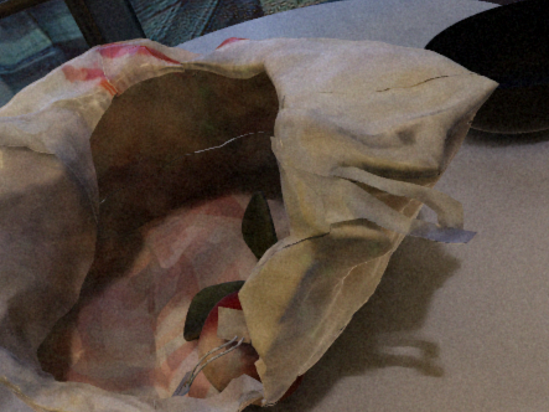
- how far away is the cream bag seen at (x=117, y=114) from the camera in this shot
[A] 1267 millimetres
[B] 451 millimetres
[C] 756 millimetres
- [B] 451 millimetres
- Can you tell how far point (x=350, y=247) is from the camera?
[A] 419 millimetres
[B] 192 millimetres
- [B] 192 millimetres
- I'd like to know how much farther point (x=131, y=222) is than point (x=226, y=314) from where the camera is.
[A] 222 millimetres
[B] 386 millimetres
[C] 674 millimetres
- [A] 222 millimetres
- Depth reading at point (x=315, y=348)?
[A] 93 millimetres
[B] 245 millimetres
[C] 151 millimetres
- [B] 245 millimetres
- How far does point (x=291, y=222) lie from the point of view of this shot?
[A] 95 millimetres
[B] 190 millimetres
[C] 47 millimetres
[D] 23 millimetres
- [B] 190 millimetres
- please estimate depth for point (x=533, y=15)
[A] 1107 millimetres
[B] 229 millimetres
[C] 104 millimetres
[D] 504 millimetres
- [D] 504 millimetres
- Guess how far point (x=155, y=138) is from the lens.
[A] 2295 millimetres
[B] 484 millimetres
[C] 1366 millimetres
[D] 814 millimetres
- [B] 484 millimetres
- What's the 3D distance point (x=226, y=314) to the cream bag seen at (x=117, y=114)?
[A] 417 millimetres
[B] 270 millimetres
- [B] 270 millimetres
